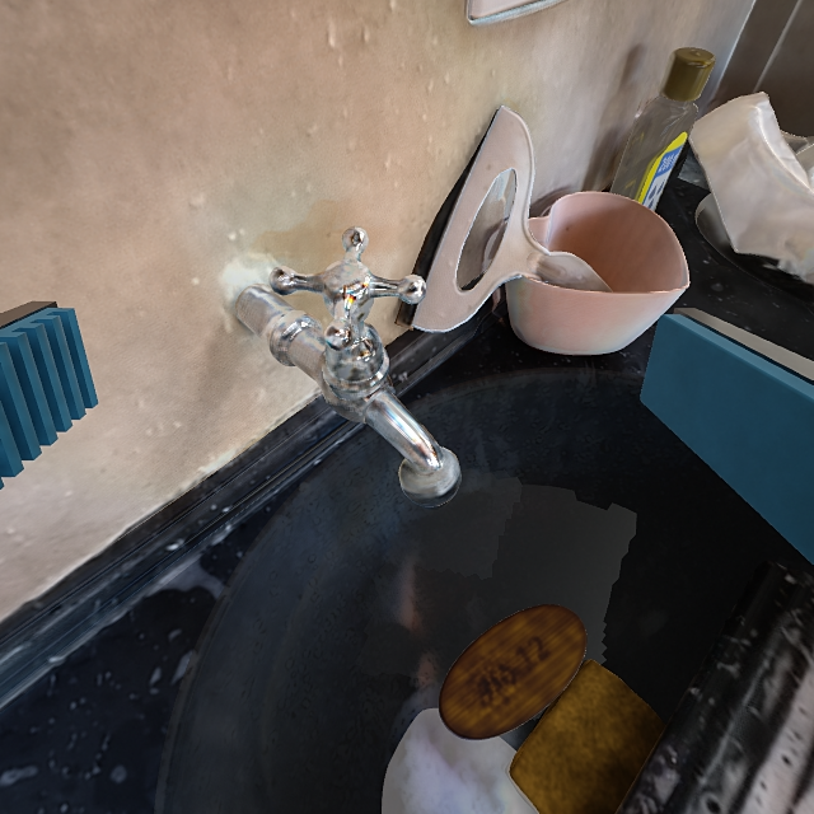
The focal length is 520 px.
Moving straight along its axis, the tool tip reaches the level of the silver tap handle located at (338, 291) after seventy-seven millimetres.
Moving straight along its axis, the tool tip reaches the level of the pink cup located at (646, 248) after three hundred eighteen millimetres.
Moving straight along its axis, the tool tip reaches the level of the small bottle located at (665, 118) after three hundred thirty-eight millimetres.
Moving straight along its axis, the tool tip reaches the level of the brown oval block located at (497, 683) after one hundred seventy-six millimetres.
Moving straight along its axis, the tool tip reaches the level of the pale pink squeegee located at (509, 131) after two hundred fifty-six millimetres.
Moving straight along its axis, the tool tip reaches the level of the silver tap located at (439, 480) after eighty-seven millimetres.
